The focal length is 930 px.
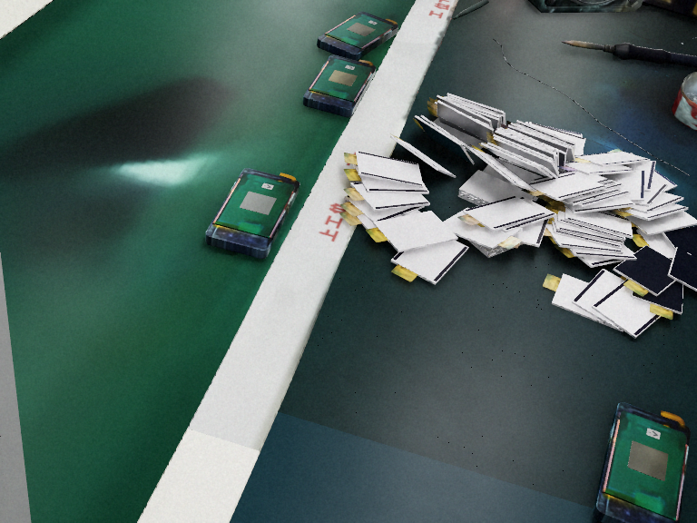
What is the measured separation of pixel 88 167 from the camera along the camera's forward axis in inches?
33.57

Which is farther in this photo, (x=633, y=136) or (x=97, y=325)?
(x=633, y=136)

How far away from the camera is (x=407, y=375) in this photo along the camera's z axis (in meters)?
0.709

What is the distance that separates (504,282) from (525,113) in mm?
315

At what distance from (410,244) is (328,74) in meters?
0.297

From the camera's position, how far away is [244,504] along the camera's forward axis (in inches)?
23.55

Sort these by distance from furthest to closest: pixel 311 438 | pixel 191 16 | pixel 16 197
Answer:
pixel 191 16 > pixel 16 197 > pixel 311 438

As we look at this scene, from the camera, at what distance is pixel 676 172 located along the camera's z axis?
100.6 centimetres

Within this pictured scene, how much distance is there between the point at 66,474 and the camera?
23.44 inches

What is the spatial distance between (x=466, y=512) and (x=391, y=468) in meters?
0.058

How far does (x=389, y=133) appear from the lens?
38.35 inches

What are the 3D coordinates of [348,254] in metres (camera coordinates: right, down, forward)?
(0.000, -0.006, 0.811)

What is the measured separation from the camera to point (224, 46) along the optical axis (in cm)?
107.2

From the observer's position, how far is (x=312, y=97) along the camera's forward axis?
3.234ft

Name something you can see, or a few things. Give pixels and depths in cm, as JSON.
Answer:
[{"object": "green circuit board", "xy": [358, 44], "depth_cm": 109.4}]

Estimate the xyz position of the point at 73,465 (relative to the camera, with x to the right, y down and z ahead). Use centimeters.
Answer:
(-17.8, 13.2, 60.2)

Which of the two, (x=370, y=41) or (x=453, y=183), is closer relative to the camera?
(x=453, y=183)

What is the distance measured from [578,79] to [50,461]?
805 millimetres
